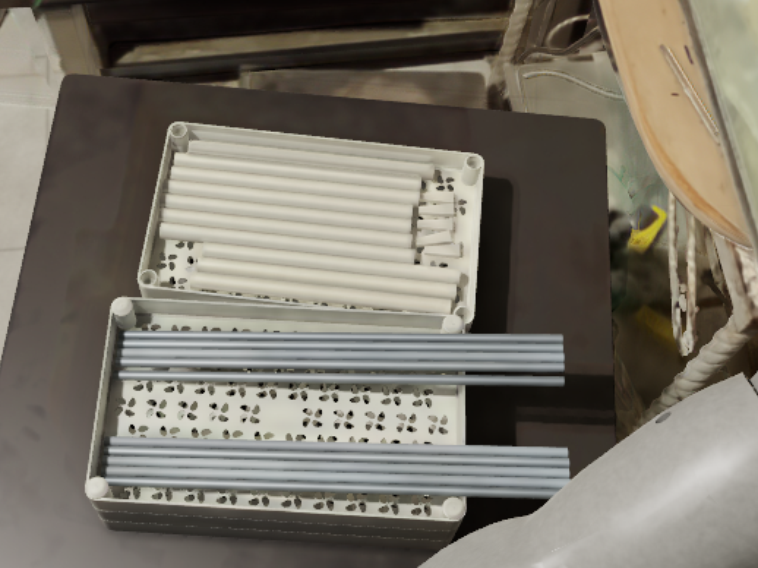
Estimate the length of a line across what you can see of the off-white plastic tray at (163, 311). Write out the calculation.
Actual span ≈ 32.1 cm
Edge pixels: (96, 402), (465, 423)
Span in pixels = sqrt((465 - 96)^2 + (423 - 402)^2) = 370 px
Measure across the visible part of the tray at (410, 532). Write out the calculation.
Actual span ≈ 30.1 cm
Edge pixels: (98, 513), (453, 536)
Span in pixels = sqrt((453 - 98)^2 + (536 - 513)^2) = 356 px
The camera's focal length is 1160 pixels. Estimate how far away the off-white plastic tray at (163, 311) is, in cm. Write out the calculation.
Distance from the camera = focal length * actual span / span in pixels = 1160 * 32.1 / 370 = 100.6 cm
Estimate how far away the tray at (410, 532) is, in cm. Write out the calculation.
Distance from the camera = focal length * actual span / span in pixels = 1160 * 30.1 / 356 = 98.1 cm
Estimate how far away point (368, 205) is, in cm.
112.0
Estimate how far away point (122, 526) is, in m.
1.016
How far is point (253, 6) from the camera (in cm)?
202.8
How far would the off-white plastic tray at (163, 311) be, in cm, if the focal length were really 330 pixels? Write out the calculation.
Distance from the camera = focal length * actual span / span in pixels = 330 * 32.1 / 370 = 28.6 cm
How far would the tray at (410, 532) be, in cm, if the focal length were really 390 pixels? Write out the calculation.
Distance from the camera = focal length * actual span / span in pixels = 390 * 30.1 / 356 = 33.0 cm
